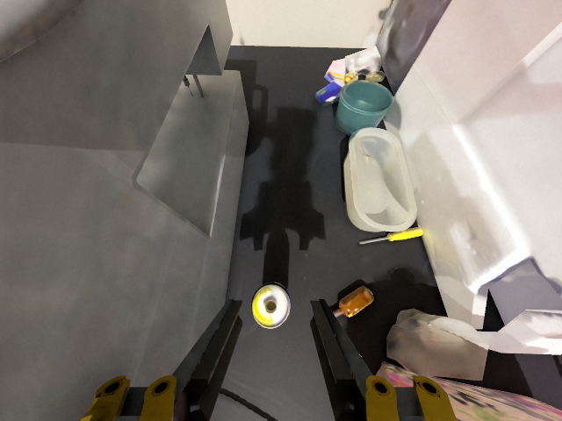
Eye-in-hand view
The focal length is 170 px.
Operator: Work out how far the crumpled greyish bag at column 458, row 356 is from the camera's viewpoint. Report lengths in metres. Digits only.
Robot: 0.166
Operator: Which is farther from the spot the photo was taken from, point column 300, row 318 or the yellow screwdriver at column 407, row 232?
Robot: yellow screwdriver at column 407, row 232
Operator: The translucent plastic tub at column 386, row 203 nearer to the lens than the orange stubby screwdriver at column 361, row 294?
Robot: No.
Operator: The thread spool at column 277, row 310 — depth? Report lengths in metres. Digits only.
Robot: 0.137
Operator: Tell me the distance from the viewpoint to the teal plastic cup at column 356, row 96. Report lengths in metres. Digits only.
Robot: 0.386
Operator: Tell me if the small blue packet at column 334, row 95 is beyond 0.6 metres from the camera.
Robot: No.
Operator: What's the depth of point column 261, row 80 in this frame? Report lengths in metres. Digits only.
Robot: 0.468
